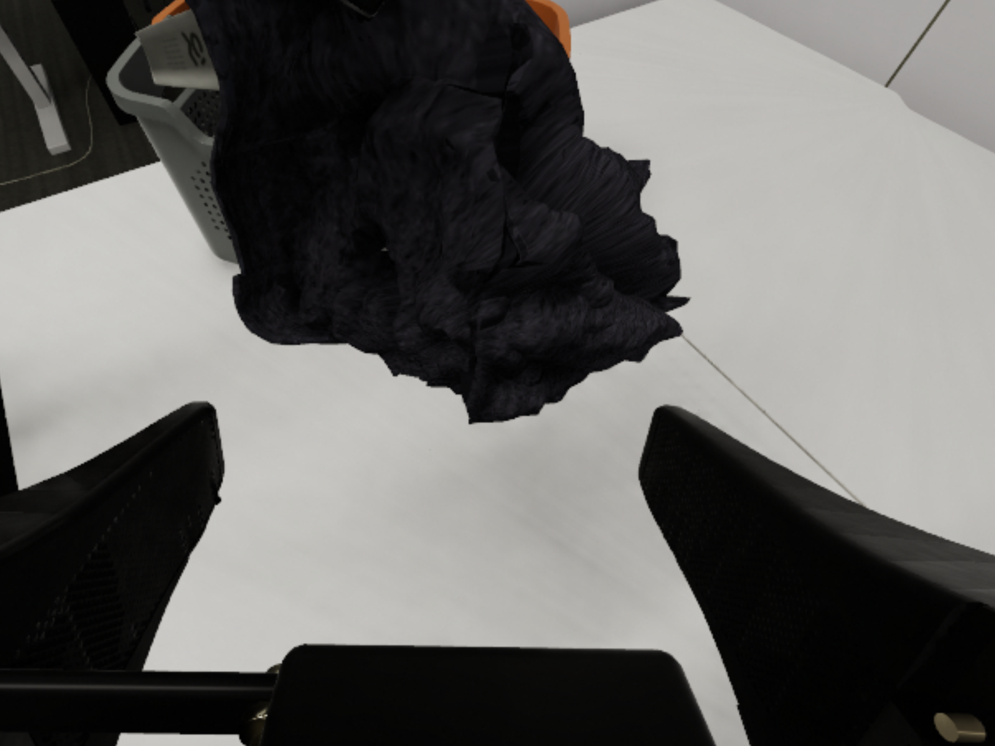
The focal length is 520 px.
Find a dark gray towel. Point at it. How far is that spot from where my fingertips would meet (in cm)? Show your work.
Where the fingertips would meet: at (441, 436), depth ≈ 12.3 cm
Dark gray towel: at (406, 147), depth ≈ 15.0 cm
Ahead = object depth − fingertip depth = 15.0 − 12.3 = 2.7 cm
Right of the fingertips ≈ -1.0 cm
Down from the fingertips ≈ -8.0 cm
Total distance = √(ahead² + right² + down²) = √(2.7² + (-1.0)² + (-8.0)²) = 8.5 cm
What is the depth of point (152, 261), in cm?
58.5
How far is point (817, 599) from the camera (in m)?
0.07
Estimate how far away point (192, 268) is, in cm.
58.0
